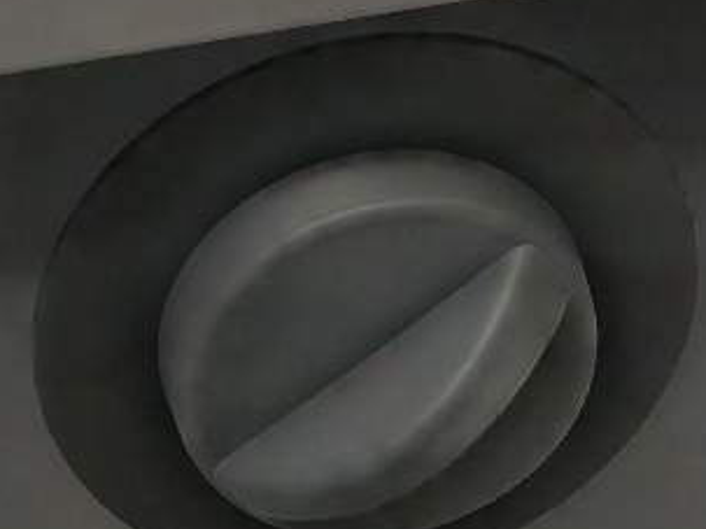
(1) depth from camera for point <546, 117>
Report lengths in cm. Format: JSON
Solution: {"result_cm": 25.5}
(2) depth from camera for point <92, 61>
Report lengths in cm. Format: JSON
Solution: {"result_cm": 24.4}
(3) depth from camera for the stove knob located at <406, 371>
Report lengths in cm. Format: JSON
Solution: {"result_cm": 25.2}
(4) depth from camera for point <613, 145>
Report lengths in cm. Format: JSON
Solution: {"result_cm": 25.8}
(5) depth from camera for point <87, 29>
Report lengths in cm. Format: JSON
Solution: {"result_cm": 23.4}
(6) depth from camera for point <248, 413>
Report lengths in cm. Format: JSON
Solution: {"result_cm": 25.7}
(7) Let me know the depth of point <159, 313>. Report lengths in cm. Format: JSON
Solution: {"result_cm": 25.9}
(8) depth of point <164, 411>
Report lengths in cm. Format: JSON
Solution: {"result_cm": 26.5}
